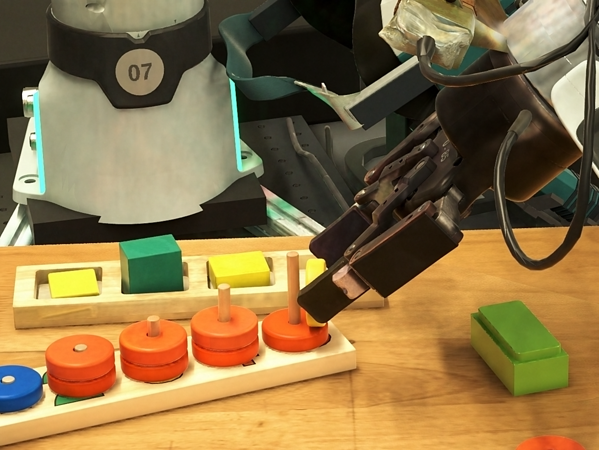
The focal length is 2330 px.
the surface at (374, 15) distance from viewpoint (feet):
5
the surface at (60, 404) depth from viewpoint (feet):
4
viewer distance to the green brick seen at (498, 326) (feet):
4
